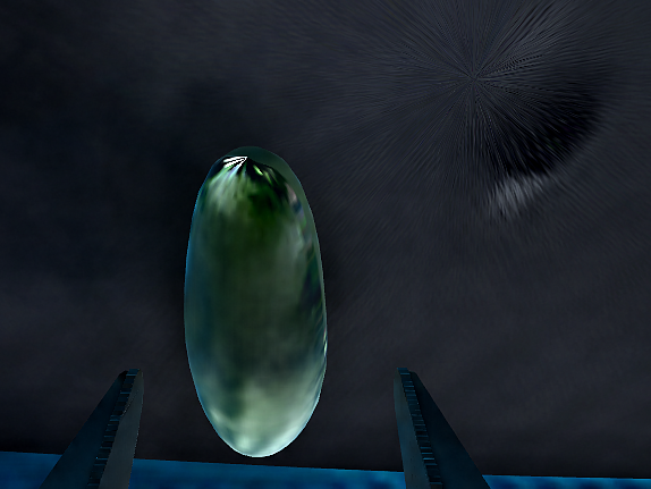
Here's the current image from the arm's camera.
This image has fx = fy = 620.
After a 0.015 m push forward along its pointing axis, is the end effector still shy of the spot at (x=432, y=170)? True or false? true
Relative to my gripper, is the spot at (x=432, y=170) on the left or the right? right
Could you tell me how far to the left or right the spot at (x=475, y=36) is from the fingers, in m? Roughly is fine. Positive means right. 0.04
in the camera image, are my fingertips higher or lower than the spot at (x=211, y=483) higher
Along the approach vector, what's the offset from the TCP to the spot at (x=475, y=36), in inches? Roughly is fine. 1
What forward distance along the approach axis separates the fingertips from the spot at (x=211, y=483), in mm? 14
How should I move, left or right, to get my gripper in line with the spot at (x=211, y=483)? left
